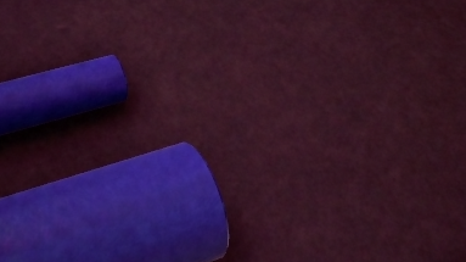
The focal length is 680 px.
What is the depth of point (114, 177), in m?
0.16
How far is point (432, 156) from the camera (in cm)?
22.0
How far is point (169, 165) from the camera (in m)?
0.17
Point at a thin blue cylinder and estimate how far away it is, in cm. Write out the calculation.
Location: (89, 77)
Edge pixels: (31, 75), (43, 123)
Size in pixels = √((43 - 31)² + (123 - 75)²) = 49 px
True size ≈ 1.4 cm
Depth = focal length · true size / size in pixels = 680 · 1.4 / 49 = 19.4 cm
